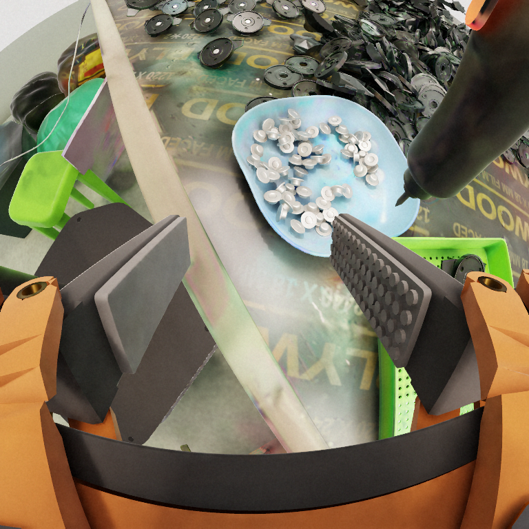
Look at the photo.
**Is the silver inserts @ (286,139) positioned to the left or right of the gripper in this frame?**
right

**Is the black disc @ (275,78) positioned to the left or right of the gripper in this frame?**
right

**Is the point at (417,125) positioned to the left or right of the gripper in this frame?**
right

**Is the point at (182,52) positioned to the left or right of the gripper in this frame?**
left

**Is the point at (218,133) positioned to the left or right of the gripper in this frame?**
left

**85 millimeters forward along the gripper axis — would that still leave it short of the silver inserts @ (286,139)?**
yes

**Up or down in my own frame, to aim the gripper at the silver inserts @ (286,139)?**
up

